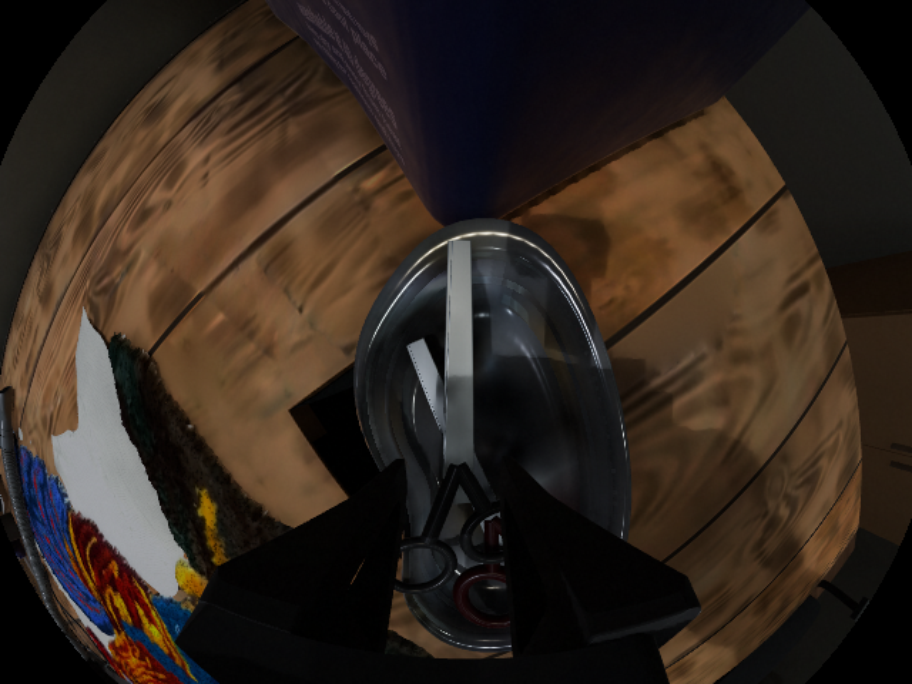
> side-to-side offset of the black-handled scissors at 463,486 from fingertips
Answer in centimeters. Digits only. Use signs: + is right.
0.4
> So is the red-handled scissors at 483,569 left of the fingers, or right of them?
right
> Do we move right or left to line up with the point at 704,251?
right
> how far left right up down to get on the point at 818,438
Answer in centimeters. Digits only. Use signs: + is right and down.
(32.9, 6.0)
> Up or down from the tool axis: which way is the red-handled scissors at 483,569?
down
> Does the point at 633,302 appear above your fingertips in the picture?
yes
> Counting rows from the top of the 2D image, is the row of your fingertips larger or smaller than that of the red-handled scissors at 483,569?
smaller
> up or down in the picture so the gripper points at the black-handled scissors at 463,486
down
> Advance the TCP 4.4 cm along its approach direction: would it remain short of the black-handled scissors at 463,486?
no
